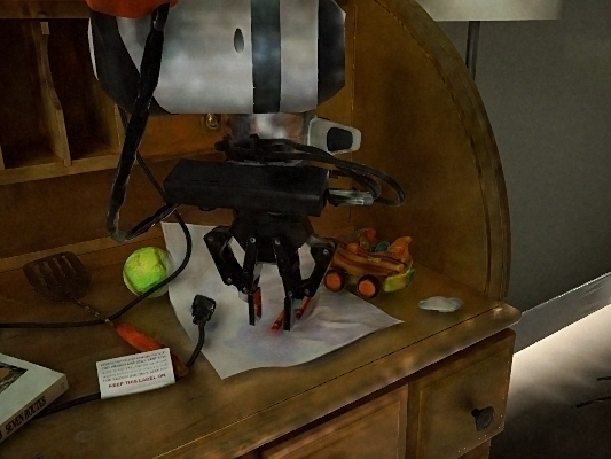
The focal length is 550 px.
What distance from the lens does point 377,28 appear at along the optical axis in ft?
2.40

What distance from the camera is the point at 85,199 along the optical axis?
0.83 m

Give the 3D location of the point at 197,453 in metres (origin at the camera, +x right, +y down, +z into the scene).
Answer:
(-0.086, 0.178, 0.440)

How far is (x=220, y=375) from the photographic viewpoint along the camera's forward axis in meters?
0.50

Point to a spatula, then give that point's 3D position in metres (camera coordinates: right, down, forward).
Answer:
(130, 332), at (-0.183, 0.107, 0.577)

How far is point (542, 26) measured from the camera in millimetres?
1455

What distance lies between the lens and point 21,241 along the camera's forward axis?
31.26 inches

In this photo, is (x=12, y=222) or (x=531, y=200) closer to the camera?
(x=12, y=222)

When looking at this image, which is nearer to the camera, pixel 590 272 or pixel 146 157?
pixel 146 157

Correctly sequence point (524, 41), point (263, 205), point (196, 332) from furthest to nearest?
point (524, 41)
point (196, 332)
point (263, 205)

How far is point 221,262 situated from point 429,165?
12.01 inches

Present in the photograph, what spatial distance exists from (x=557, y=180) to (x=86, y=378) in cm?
157.0

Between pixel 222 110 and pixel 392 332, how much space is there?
0.32 m

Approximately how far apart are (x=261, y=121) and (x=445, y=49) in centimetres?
29.0

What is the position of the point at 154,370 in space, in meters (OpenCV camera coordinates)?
(-0.139, 0.129, 0.511)

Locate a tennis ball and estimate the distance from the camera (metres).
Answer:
(151, 266), 0.647 metres

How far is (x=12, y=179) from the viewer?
63.7 cm

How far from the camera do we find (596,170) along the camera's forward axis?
1824 millimetres

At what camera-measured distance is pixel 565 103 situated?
1615mm
